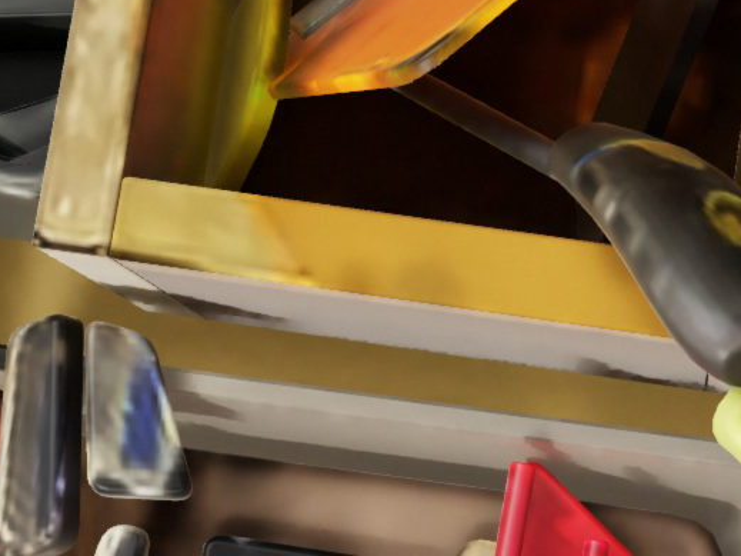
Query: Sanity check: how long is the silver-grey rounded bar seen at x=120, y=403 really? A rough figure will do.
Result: 3 cm
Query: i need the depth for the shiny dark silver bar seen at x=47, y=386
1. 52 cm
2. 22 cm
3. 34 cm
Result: 1
